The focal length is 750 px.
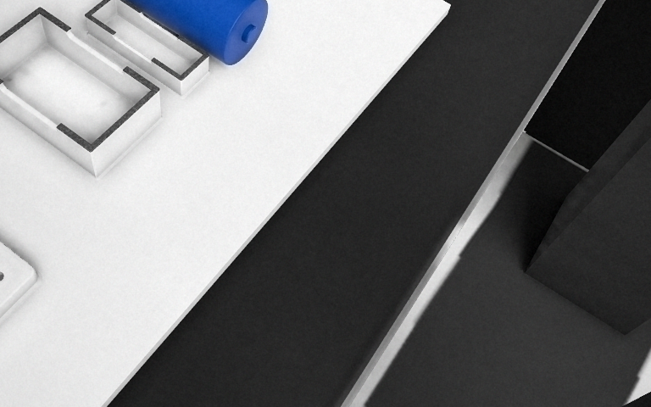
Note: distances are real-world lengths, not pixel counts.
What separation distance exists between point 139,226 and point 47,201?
0.037m

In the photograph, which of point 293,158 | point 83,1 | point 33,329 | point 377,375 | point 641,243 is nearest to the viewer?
point 33,329

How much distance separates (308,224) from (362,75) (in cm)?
7.8

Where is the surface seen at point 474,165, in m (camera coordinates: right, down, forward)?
(0.066, -0.017, 0.332)

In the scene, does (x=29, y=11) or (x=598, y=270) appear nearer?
(x=29, y=11)

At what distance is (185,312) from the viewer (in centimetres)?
27.5

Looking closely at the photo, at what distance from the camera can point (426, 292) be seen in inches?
36.80

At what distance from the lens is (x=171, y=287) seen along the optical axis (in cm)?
27.6

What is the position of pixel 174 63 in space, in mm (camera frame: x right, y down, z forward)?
(-67, -62, 326)

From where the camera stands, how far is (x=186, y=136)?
30.9cm

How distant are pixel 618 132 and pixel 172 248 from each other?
1346 mm

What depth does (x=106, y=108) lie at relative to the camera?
12.19 inches

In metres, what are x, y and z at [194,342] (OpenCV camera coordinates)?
(-0.048, 0.051, 0.275)

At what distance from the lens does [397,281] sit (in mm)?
299

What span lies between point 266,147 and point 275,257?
0.157 feet

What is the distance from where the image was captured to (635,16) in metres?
1.632

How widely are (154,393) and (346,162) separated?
12.4cm

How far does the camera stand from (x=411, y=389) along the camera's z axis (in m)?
0.873

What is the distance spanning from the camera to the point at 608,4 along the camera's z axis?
5.375ft

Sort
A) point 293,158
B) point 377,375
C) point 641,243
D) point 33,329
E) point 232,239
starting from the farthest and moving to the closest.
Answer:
point 377,375, point 641,243, point 293,158, point 232,239, point 33,329

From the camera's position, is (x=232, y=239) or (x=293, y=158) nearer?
(x=232, y=239)

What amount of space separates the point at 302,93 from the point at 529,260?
71.3 cm

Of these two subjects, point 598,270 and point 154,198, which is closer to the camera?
point 154,198
